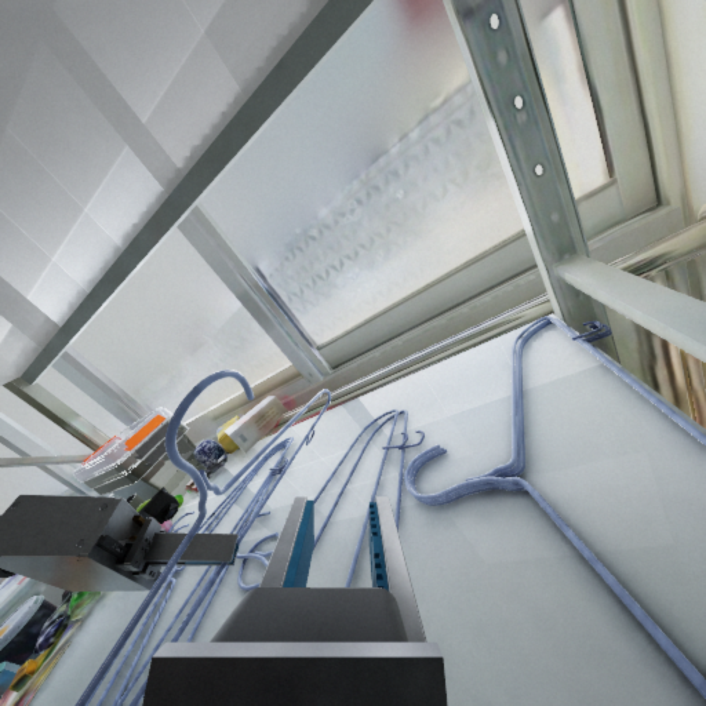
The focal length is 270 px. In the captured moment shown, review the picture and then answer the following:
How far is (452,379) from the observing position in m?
0.41

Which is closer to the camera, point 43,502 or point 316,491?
point 43,502

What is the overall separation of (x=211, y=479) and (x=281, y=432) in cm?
50.4

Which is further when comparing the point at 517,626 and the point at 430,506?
the point at 430,506

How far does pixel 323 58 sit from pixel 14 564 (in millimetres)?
563

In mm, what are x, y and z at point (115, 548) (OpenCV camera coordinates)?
(-204, 168, 228)

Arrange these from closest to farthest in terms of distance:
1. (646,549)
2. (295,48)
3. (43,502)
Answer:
(646,549)
(43,502)
(295,48)

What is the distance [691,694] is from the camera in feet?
0.42

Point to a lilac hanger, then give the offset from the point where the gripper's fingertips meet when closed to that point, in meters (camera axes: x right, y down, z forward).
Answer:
(608, 577), offset (0.161, 0.059, 0.040)

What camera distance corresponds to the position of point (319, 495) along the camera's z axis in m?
0.37

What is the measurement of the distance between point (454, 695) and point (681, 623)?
136 mm

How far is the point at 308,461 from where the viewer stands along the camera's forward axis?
0.47m

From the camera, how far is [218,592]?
349 millimetres

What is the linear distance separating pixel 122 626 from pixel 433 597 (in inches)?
20.14

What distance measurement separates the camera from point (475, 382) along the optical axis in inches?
14.98

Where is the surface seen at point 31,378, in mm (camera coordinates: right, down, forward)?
(-813, 64, 669)

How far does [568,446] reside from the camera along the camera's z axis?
0.800ft

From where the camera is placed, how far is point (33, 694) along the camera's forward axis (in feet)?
1.30
